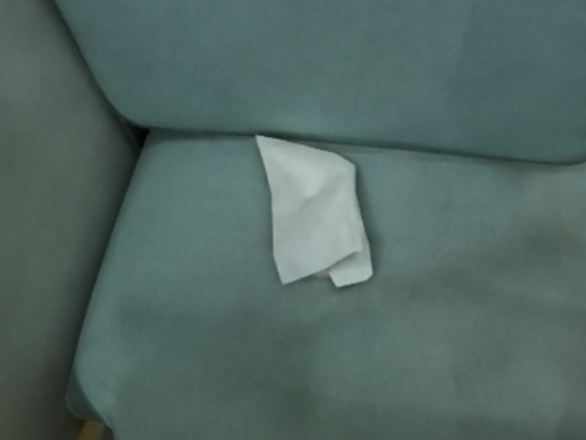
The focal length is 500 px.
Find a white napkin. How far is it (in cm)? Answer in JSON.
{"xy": [323, 229], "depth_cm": 49.7}
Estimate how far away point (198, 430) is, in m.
0.464
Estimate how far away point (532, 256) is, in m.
0.464
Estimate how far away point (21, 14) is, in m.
0.441
